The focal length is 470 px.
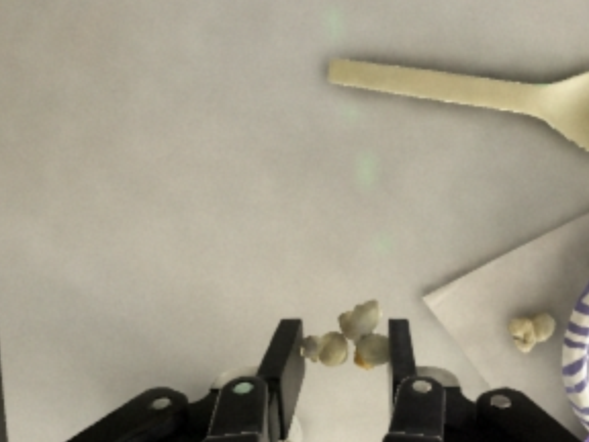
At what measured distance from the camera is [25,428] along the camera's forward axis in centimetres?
30.8

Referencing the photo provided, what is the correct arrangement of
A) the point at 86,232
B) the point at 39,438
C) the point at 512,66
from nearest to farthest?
the point at 512,66 < the point at 86,232 < the point at 39,438

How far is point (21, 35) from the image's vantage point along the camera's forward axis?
238 millimetres

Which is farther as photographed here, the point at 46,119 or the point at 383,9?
the point at 46,119

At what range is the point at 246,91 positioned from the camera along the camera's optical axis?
227 millimetres

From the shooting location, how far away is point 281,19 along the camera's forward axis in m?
0.216

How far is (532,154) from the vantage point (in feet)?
0.690

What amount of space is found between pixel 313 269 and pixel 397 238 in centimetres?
4.7

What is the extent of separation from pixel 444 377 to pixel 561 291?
0.477ft

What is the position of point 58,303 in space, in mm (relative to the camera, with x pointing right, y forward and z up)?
(-124, 277, -47)

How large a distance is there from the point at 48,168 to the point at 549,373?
0.283m

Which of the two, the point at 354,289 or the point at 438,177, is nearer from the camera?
the point at 438,177

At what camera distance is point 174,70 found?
0.756ft

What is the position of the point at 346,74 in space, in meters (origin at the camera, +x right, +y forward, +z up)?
(0.025, 0.213, 0.064)

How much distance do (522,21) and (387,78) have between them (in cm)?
6.3

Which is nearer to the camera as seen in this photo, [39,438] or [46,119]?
[46,119]

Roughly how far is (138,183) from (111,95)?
40mm

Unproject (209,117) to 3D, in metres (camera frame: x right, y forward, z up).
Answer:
(-0.036, 0.234, 0.046)

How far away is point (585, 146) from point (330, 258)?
133mm

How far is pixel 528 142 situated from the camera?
209mm

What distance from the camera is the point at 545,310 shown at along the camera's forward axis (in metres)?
0.229

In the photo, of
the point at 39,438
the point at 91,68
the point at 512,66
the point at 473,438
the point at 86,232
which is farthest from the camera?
the point at 39,438

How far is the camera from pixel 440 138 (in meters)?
0.216
